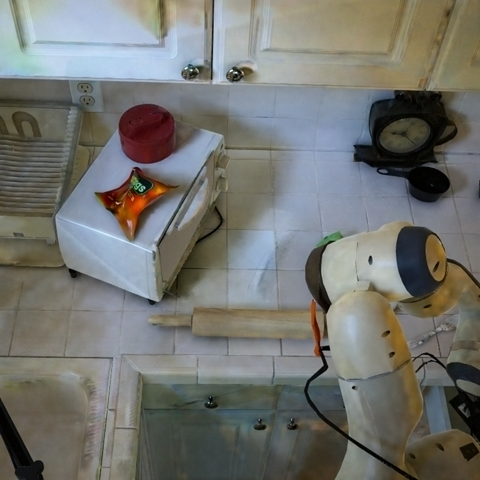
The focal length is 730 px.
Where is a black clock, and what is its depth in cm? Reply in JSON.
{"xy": [407, 126], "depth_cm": 172.0}
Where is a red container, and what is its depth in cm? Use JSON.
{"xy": [158, 128], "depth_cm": 151.9}
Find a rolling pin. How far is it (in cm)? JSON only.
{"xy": [287, 321], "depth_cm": 149.0}
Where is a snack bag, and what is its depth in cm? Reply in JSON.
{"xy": [136, 194], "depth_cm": 141.3}
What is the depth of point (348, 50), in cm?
122.1
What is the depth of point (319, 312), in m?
1.512
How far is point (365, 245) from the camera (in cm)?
105.9
